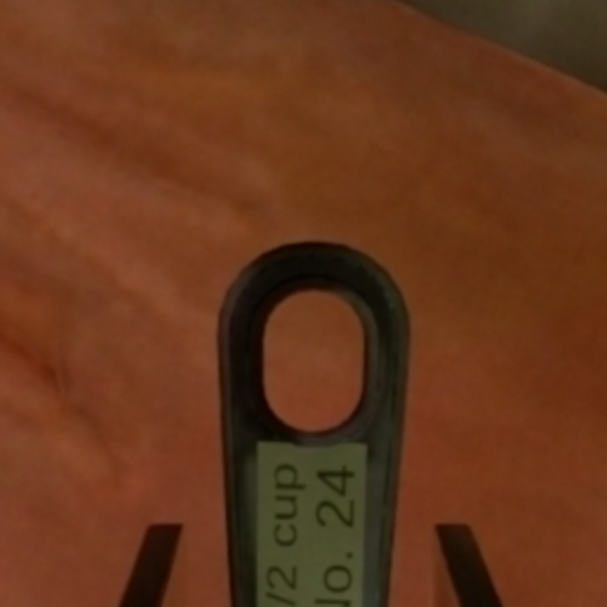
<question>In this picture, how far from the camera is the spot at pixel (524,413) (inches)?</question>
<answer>11.3 inches</answer>
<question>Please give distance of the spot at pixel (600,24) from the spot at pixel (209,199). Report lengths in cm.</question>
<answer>17.8 centimetres</answer>
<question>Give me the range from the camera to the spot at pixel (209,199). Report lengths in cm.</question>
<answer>29.3 centimetres</answer>
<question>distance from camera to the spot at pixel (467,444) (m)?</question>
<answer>0.285 metres</answer>
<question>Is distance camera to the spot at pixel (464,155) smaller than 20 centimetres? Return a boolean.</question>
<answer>False</answer>
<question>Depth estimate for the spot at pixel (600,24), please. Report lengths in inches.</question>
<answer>15.8 inches</answer>
